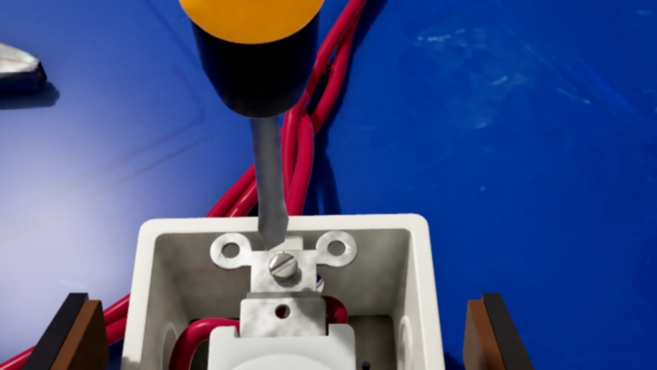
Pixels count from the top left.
how far is pixel [259, 31] from the white socket seen at [269, 294] in real life
Give it in millimetres. Spell it out.
Answer:
eighty-four millimetres
How far does the camera sit from the yellow handled screwdriver seen at [239, 63] in millimetres? Spell it out.
Answer:
one hundred four millimetres
which is nearer, the white socket seen at [269, 294] or pixel [45, 313]
Answer:
the white socket seen at [269, 294]
Report the point-to-point distance between pixel [578, 235] and pixel [1, 215]. Give it in millimetres. Spell it out.
Answer:
one hundred seventy-eight millimetres
which one closer to camera, pixel [95, 13] or pixel [578, 235]?
Answer:
pixel [578, 235]
Is it more than 100 millimetres from the camera to pixel [511, 203]? Return a boolean.
Answer:
true
